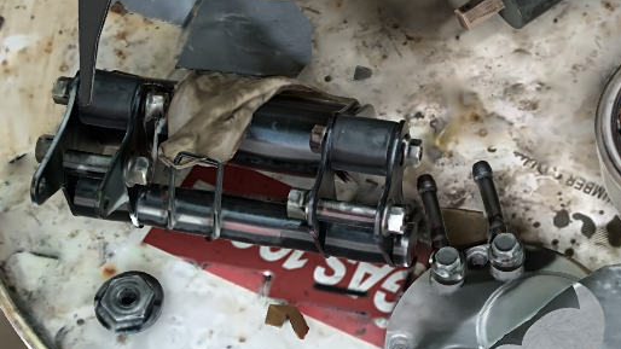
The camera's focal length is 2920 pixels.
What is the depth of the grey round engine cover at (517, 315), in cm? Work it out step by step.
Physical size ≈ 10.3 cm
Opposite edges: (404, 293), (602, 333)
Apparent size = √((602 - 404)² + (333 - 293)²) = 202 px
Depth = focal length · physical size / apparent size = 2920 · 10.3 / 202 = 148.9 cm
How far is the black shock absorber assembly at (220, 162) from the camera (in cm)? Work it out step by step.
Physical size ≈ 18.9 cm
Opposite edges: (38, 136), (402, 188)
Apparent size = √((402 - 38)² + (188 - 136)²) = 368 px
Depth = focal length · physical size / apparent size = 2920 · 18.9 / 368 = 150.0 cm
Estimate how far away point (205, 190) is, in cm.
150.3
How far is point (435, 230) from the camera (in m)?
1.481
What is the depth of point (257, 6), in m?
1.584
